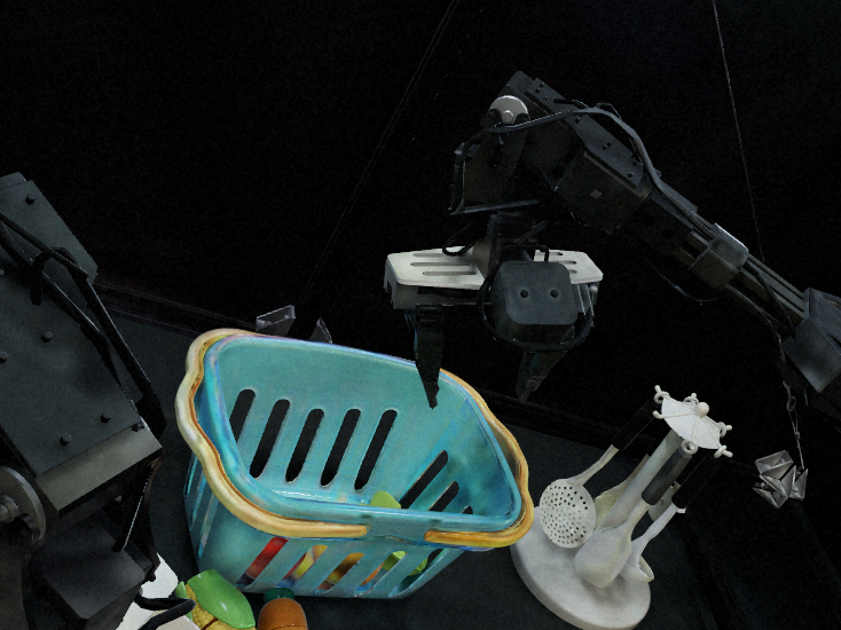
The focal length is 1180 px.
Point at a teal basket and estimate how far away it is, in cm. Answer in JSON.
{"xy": [240, 502], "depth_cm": 76.5}
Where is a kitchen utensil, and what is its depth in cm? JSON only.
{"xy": [612, 548], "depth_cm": 101.6}
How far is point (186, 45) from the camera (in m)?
0.942
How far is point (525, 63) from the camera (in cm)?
100.2
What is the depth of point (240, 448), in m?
0.940
